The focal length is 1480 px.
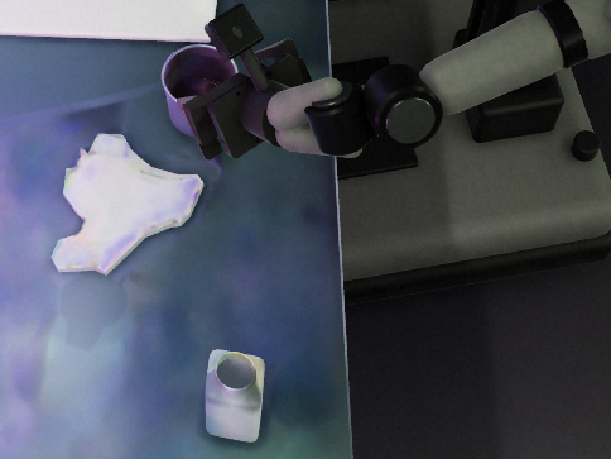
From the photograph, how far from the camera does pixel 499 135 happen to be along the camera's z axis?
7.382 feet

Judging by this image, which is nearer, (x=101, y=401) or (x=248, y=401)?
(x=248, y=401)

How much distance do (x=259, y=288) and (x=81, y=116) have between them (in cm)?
28.3

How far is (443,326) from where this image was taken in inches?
91.93

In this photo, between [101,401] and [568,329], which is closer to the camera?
[101,401]

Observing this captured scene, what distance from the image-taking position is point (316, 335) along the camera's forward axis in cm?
151.3

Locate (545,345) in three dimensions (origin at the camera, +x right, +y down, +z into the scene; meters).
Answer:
(0.372, 0.180, 2.330)

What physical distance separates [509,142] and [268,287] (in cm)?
83.2

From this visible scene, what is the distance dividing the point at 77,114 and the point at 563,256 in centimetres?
94.7

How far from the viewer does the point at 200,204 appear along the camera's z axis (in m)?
1.575

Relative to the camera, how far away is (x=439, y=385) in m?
2.290

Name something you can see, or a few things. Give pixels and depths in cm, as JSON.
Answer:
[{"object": "white cloth", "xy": [110, 209], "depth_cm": 154.6}, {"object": "square bottle", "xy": [226, 412], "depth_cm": 139.0}]

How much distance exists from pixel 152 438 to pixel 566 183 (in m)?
0.989

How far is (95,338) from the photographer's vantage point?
1.498 m

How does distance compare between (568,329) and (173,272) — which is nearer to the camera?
(173,272)

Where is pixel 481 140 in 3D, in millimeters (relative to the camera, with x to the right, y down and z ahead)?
(264, -133, 2253)

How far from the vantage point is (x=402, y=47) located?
2335 mm

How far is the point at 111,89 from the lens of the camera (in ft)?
5.362
